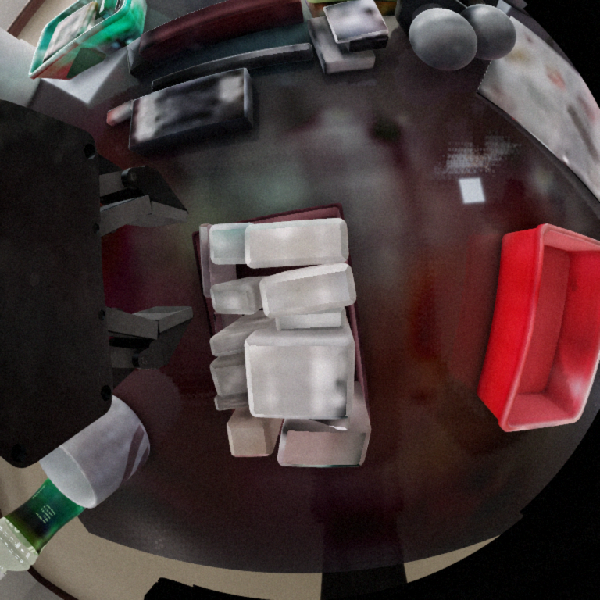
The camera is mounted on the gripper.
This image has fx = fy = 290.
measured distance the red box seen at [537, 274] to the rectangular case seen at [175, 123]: 27.6 centimeters.
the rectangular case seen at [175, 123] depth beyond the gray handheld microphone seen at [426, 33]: 5.1 centimeters.
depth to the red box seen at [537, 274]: 14.2 centimeters.
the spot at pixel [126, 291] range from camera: 22.9 centimeters.
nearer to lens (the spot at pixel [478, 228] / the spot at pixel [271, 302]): The spot at pixel [271, 302].
